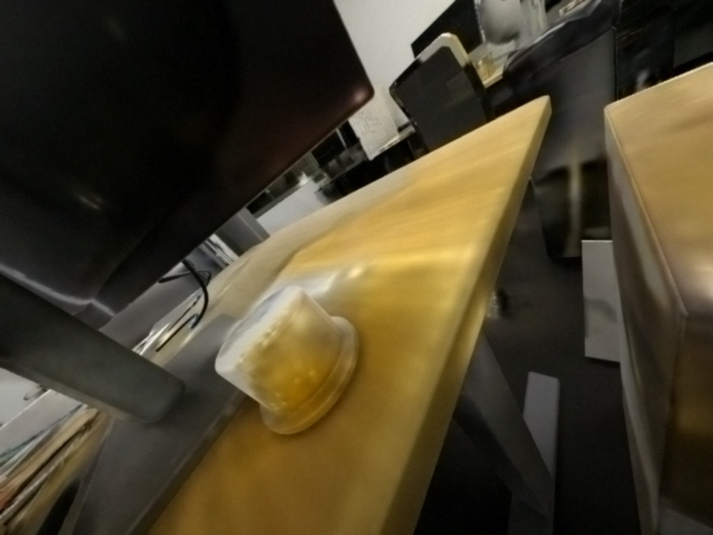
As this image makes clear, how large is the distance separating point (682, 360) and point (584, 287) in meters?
0.676

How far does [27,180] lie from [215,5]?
189mm

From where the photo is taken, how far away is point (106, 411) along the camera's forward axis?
168 mm

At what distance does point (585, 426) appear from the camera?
1.768 ft

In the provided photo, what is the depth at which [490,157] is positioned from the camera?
223 mm

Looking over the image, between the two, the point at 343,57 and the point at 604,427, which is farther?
the point at 604,427

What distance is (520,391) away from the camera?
66.2cm

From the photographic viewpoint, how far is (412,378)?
0.087 meters

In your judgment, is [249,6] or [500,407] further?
[500,407]

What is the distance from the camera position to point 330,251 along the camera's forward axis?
28.5cm

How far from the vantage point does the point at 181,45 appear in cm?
9.6

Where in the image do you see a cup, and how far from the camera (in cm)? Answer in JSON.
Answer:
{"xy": [319, 363], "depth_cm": 9.9}

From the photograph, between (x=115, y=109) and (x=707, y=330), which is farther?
(x=115, y=109)

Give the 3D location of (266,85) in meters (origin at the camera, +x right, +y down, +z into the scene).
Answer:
(-0.046, -0.094, 0.108)

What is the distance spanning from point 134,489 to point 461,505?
0.777 metres

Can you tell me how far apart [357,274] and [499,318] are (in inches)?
36.92

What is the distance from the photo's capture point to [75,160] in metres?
0.133

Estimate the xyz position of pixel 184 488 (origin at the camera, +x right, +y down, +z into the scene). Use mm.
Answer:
(-91, 117, 111)
